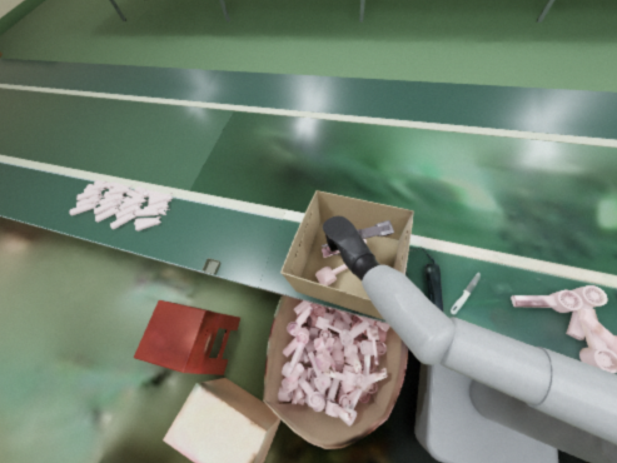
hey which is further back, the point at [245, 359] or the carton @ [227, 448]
Between the point at [245, 359] and the carton @ [227, 448], the greater distance from the camera belongs to the point at [245, 359].
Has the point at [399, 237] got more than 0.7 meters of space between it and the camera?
Yes
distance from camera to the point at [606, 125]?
Seen from the camera, the point at [606, 125] lies at a depth of 1.124 meters.
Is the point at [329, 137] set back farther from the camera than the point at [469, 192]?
Yes
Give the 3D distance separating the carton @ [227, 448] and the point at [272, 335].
The estimated distance from the point at [272, 335] to the carton @ [227, 448] is 0.498 meters.
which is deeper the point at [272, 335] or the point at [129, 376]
As for the point at [272, 335] and the point at [129, 376], the farther away is the point at [129, 376].
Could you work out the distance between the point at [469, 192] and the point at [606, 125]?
The point at [469, 192] and the point at [606, 125] are 0.674 meters apart.
